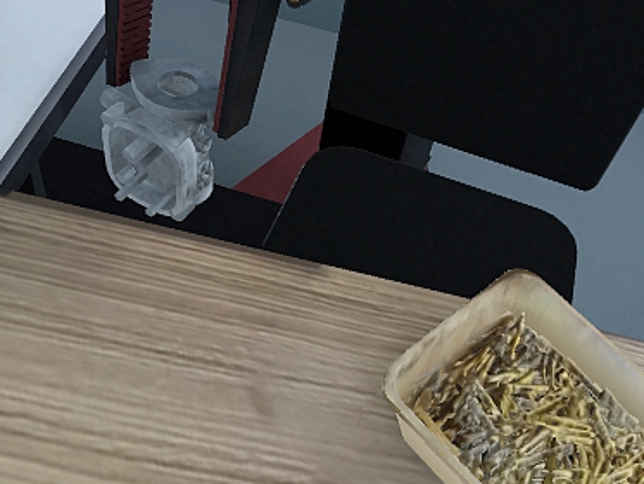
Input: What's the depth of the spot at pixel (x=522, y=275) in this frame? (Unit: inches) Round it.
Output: 16 inches.
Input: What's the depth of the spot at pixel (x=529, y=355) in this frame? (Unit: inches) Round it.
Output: 16 inches.
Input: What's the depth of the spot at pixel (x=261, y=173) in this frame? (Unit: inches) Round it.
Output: 60 inches.
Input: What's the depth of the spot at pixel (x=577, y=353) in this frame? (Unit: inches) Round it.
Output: 16 inches.
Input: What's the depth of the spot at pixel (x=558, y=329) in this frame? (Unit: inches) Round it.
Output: 16 inches.
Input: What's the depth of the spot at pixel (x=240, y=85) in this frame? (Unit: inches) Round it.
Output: 13 inches.
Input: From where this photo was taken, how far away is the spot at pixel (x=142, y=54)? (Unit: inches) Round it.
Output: 14 inches.
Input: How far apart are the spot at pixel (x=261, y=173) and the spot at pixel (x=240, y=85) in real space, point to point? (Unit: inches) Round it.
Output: 47 inches.
